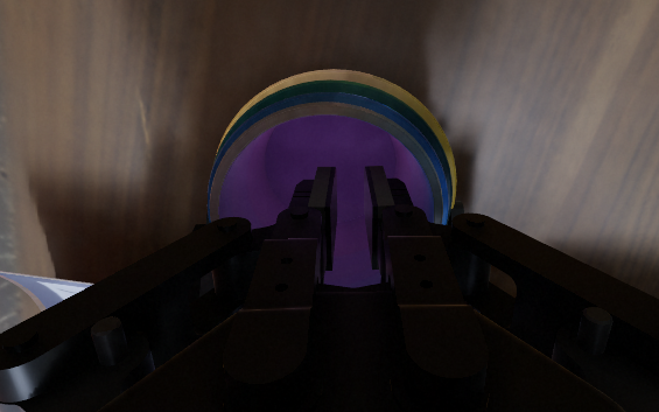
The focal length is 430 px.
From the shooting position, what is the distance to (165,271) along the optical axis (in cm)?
9.7

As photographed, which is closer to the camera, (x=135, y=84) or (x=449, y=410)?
(x=449, y=410)

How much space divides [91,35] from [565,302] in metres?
0.191

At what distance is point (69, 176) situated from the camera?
20.3 cm

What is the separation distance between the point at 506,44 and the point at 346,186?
0.091 metres

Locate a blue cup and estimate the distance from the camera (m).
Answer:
(381, 107), 0.126 m

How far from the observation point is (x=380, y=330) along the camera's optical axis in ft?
0.259

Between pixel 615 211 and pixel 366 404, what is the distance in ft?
0.645

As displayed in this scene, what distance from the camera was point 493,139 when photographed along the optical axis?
0.623ft

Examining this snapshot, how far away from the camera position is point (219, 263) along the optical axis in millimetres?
106

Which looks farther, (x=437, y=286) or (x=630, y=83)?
(x=630, y=83)

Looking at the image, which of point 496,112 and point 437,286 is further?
point 496,112

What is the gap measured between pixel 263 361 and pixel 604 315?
0.204ft

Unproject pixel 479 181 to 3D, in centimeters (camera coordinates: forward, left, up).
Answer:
(19.9, -7.2, 1.2)

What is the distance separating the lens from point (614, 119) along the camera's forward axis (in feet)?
0.605

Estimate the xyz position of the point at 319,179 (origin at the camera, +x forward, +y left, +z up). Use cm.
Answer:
(14.5, 0.3, 0.9)

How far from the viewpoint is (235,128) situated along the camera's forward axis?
0.452ft

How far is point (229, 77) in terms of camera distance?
7.14 inches
